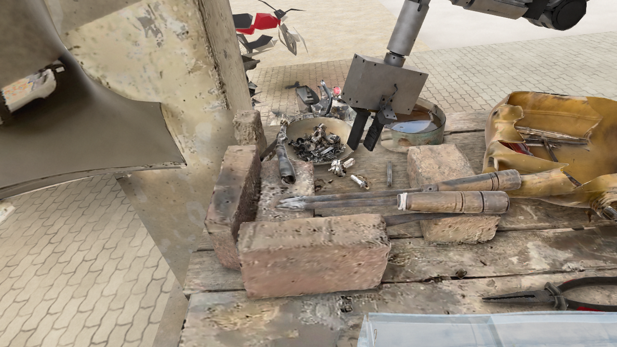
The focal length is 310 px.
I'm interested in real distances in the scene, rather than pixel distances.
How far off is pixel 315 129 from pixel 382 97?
0.245 m

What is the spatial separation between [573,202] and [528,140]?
0.247 meters

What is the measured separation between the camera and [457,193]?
1.570 ft

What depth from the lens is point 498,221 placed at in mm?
486

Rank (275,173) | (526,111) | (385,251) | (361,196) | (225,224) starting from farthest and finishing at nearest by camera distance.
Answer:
(526,111), (275,173), (361,196), (225,224), (385,251)

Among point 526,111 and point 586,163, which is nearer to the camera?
point 586,163

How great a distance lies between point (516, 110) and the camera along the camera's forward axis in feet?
2.093

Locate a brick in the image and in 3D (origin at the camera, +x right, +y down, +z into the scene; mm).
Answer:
(326, 241), at (24, 92, 423)

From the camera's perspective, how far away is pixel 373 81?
547 millimetres

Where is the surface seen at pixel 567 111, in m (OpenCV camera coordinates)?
(0.560, -0.135, 0.675)

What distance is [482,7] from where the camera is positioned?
1.768 ft

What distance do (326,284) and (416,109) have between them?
547 mm

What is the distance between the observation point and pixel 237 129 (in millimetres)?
712

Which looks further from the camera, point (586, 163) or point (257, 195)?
point (586, 163)

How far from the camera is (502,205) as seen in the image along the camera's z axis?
45.6 cm

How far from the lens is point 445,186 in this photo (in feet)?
1.664

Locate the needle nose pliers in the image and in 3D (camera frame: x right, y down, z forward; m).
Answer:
[548, 291], at (0.333, 0.163, 0.433)

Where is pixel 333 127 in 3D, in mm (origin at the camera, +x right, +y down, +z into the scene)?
(67, -122, 827)

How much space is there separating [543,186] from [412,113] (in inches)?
14.26
